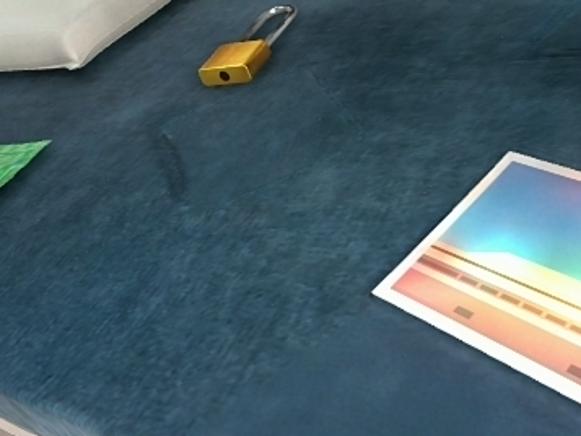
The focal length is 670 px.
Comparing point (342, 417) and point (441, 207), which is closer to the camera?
point (342, 417)

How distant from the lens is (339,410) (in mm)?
212

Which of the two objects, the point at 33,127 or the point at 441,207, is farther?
the point at 33,127

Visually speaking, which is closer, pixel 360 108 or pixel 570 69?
pixel 570 69

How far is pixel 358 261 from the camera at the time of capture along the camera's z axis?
0.260 meters

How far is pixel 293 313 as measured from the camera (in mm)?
251

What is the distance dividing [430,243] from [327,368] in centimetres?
6.3

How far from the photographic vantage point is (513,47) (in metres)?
0.341

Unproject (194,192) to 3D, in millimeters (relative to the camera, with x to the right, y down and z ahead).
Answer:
(-46, -13, 337)

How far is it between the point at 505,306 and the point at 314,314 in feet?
0.228

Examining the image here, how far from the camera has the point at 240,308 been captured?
26.3 centimetres

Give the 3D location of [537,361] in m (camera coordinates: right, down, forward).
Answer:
(0.075, 0.044, 0.196)

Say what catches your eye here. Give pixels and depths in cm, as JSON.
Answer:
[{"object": "white bag", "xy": [69, 23], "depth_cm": 50.5}, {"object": "yellow padlock", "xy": [240, 62], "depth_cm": 40.6}]

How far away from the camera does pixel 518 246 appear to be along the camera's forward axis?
0.769ft

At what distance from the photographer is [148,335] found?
270mm

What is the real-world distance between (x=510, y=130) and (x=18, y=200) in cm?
26.9

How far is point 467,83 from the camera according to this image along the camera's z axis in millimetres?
329

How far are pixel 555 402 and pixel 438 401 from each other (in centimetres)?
3.5
